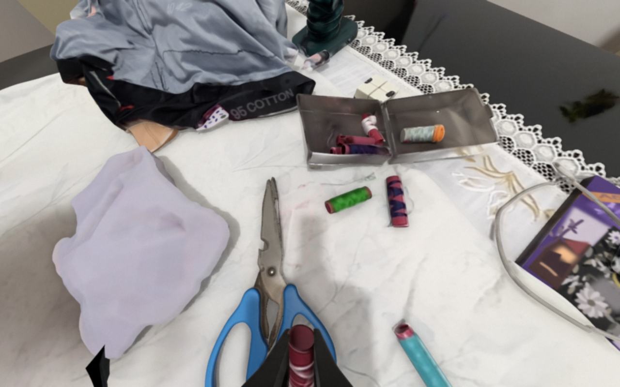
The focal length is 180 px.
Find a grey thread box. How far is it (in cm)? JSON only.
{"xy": [329, 115], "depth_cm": 22.1}
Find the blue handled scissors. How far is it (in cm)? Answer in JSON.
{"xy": [266, 286], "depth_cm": 16.7}
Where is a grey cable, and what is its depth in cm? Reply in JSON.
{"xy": [498, 233], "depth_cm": 17.5}
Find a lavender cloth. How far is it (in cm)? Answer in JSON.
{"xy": [132, 249], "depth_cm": 14.8}
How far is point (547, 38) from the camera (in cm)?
32.6
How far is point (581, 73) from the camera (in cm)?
29.1
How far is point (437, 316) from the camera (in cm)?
16.5
